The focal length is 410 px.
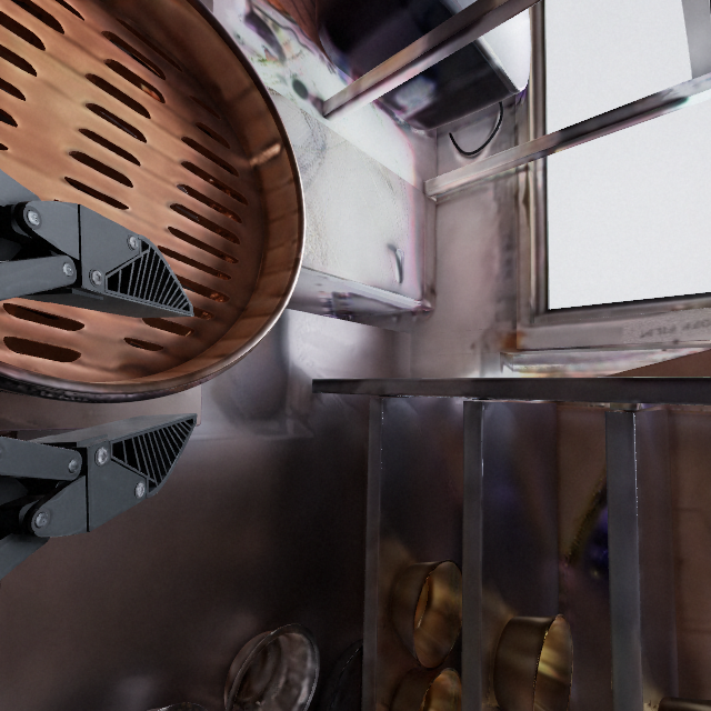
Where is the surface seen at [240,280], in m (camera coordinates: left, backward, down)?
(0.074, -0.264, -0.048)

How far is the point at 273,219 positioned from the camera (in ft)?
0.892

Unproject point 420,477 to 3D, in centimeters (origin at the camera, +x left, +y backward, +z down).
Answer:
(-10.4, -66.3, 19.5)

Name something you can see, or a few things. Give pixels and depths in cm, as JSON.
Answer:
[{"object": "steel shelf rack", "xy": [469, 514], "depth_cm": 49.7}, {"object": "basket", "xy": [184, 61], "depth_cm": 24.0}]

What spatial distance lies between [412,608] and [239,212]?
53.8cm

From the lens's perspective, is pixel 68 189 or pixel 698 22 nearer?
pixel 68 189

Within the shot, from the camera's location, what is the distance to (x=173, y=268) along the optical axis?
23.3 centimetres

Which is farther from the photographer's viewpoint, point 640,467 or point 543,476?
point 543,476

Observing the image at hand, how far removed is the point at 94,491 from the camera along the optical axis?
0.117 m

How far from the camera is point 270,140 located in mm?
254

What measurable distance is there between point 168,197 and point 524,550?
607mm

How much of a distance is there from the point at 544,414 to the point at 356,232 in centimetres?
42.5

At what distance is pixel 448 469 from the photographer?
726mm

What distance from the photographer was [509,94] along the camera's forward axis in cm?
70.7

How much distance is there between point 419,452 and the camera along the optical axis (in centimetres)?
66.3

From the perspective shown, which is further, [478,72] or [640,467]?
[478,72]

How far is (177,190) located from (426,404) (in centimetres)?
52.7

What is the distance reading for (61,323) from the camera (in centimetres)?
24.5
